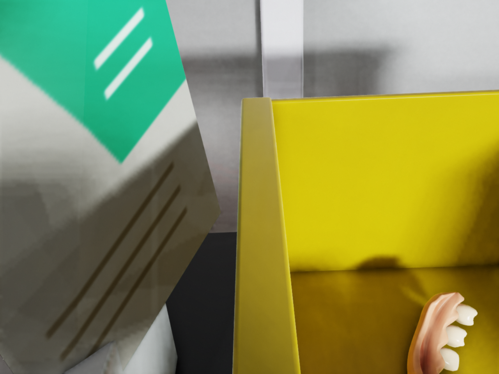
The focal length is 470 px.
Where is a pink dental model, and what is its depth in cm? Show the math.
Position in the image: (429, 353)
Edges: (416, 327), (464, 344)
Span in pixels = sqrt((464 - 416)**2 + (344 - 327)**2) = 51 px
True span ~ 1.7 cm
Distance = focal length * true span / span in pixels = 470 * 1.7 / 51 = 15.7 cm
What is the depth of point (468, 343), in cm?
16.0
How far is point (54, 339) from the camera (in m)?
0.13
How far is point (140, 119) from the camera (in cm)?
13.9
